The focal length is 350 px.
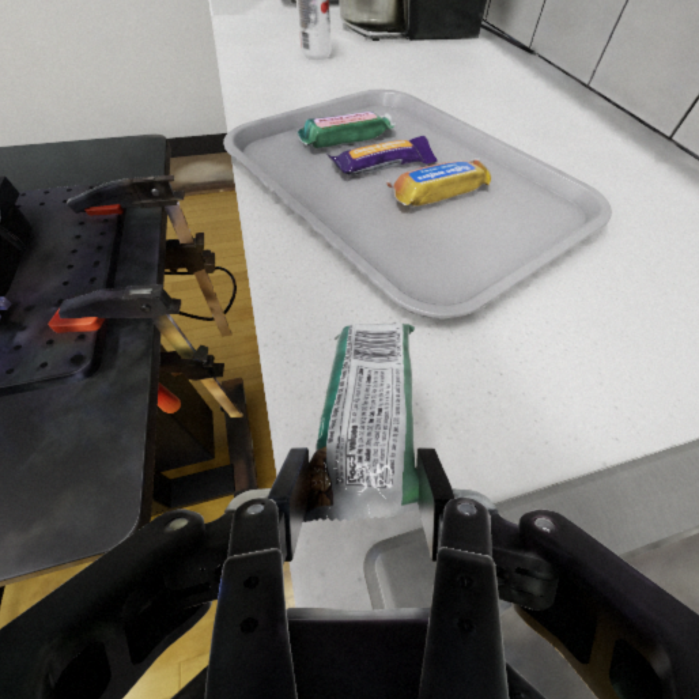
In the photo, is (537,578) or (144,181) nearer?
(537,578)

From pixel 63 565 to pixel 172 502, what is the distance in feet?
2.61

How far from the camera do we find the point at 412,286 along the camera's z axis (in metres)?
0.33

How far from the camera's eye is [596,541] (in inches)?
3.02

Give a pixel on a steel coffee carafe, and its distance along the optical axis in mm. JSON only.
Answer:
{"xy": [384, 8], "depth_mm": 739}

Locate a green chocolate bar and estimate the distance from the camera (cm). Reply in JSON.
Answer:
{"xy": [377, 437], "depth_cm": 13.9}

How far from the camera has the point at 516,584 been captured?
0.08 metres

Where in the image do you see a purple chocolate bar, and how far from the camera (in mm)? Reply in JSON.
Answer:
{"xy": [420, 150], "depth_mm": 466}

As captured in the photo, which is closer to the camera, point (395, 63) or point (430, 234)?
point (430, 234)

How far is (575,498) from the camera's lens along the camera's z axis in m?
0.21

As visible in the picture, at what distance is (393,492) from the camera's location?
129mm

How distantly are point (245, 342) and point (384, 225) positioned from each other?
1076mm

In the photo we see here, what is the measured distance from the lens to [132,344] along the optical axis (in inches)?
13.34

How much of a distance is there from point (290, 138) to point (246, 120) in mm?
91

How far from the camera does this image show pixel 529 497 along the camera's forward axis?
21.5 cm

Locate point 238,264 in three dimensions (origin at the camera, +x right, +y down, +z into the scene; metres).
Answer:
(-0.490, -0.380, 1.624)

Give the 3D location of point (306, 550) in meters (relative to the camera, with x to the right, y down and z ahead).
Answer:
(-0.024, 0.119, 0.201)

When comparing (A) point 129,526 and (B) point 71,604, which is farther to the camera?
(A) point 129,526

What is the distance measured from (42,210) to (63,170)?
11.8 cm

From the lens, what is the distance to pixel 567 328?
0.983 feet
